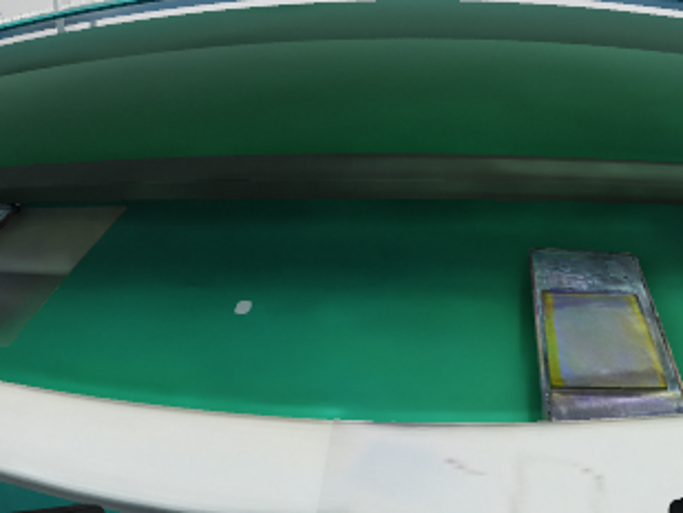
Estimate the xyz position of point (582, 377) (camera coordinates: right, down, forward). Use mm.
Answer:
(126, 65, 272)

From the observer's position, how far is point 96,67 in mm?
1149

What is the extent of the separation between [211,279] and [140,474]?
0.600 feet

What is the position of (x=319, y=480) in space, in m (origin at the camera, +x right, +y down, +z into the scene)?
(-0.011, 0.096, 0.226)

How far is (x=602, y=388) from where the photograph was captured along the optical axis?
10.39 inches

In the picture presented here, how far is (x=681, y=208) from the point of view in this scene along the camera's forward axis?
432 millimetres

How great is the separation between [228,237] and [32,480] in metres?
0.253

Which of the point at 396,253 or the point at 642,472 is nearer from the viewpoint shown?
the point at 642,472

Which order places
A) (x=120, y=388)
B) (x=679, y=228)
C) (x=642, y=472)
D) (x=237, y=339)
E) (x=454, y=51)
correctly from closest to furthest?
(x=642, y=472) < (x=120, y=388) < (x=237, y=339) < (x=679, y=228) < (x=454, y=51)

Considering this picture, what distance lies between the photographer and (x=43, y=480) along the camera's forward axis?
0.764 feet

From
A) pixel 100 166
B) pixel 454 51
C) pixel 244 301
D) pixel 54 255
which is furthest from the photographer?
pixel 454 51

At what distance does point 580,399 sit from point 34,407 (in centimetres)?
29.1

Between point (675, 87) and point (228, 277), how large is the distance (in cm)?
78.2

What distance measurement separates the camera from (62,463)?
23.8 centimetres

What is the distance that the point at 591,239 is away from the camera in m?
0.401

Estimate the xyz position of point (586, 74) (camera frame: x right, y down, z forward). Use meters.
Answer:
(0.401, -0.305, 0.828)

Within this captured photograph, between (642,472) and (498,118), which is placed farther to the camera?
(498,118)

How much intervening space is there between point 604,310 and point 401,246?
0.159 m

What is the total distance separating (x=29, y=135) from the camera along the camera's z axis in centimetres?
75.2

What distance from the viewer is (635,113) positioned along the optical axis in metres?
0.650

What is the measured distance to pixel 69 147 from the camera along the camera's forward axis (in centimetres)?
68.0

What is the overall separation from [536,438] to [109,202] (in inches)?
17.84

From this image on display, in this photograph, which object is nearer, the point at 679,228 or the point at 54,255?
the point at 679,228
